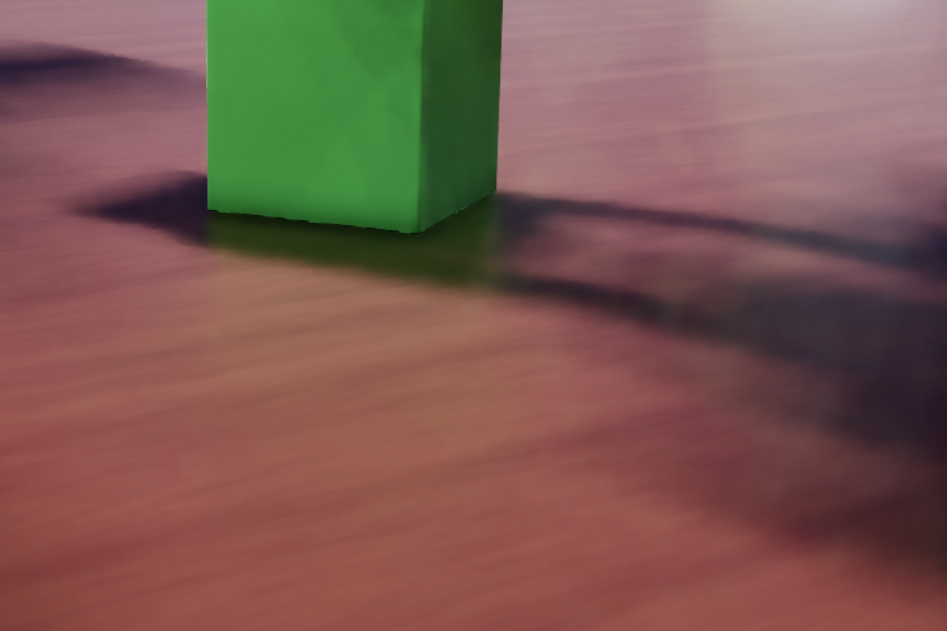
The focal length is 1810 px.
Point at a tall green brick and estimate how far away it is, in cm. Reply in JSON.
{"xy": [388, 28], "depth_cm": 23.5}
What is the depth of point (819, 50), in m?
0.437
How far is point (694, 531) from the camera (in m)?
0.143
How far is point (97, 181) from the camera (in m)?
0.272
